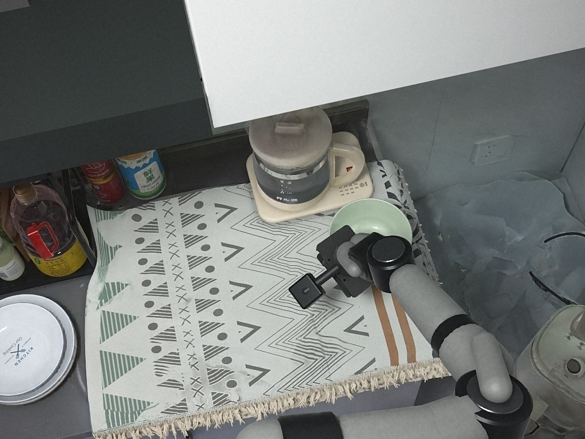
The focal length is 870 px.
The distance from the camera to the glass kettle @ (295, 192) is 1554mm.
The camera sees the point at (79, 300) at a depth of 1579mm.
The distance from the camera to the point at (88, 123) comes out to 819mm.
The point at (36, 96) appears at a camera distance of 832mm.
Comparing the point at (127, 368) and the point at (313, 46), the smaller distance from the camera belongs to the point at (313, 46).
